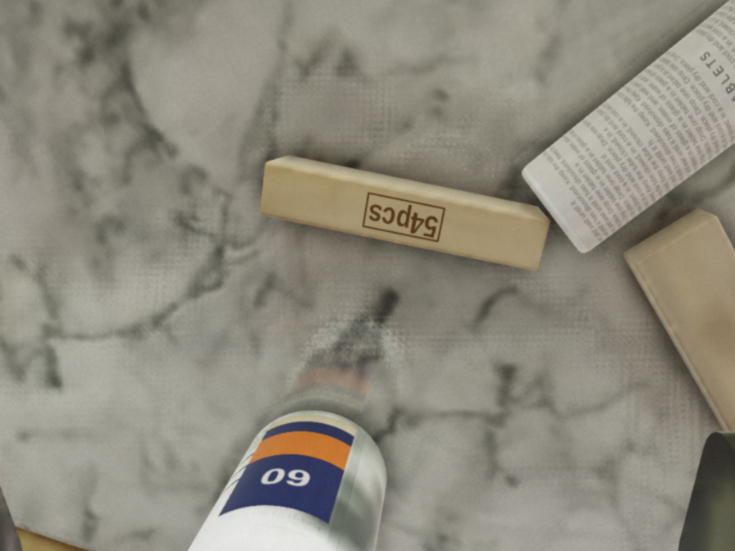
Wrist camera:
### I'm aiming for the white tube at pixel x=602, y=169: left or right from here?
right

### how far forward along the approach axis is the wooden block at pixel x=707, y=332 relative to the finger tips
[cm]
10 cm

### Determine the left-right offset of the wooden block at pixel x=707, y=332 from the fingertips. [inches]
4 in to the right

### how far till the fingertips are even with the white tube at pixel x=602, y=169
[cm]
10 cm

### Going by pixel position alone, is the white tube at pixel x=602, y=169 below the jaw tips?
no

